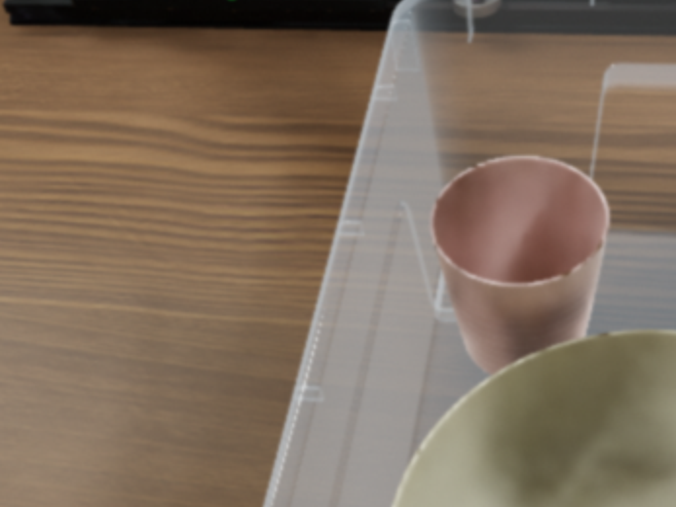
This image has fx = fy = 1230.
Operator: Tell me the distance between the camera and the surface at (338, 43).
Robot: Roughly 77.1 cm.
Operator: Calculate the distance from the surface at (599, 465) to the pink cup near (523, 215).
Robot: Roughly 12.5 cm.
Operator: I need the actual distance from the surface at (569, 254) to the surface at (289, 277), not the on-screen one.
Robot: Roughly 15.5 cm.
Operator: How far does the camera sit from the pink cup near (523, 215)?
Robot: Roughly 56.7 cm.
